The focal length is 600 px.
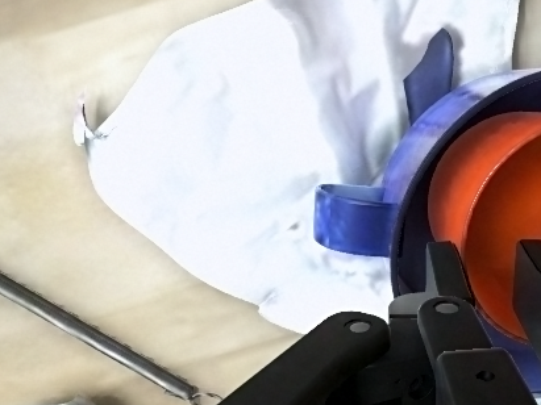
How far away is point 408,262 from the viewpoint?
0.222 meters

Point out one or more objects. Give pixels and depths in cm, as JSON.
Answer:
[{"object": "metal utensil", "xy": [154, 372], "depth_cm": 24.8}]

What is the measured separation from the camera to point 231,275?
0.739 feet

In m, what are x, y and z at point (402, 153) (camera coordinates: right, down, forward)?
(0.043, -0.016, 0.195)

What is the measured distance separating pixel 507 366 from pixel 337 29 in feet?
0.453

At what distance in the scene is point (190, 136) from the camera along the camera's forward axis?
21.2cm

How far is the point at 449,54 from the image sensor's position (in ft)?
0.666

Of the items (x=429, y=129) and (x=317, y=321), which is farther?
(x=317, y=321)

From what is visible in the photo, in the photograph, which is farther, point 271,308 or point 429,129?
point 271,308

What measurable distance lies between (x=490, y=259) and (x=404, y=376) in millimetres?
120

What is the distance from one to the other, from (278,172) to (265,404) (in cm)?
12.9

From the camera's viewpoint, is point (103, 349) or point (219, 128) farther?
point (103, 349)

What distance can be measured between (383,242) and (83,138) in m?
0.109

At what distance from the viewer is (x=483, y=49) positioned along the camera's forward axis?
0.665 ft

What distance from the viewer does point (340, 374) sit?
0.104m

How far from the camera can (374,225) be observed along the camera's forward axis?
17.6 centimetres

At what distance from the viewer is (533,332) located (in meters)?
0.140

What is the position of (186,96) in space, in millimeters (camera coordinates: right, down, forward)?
(-27, -35, 209)
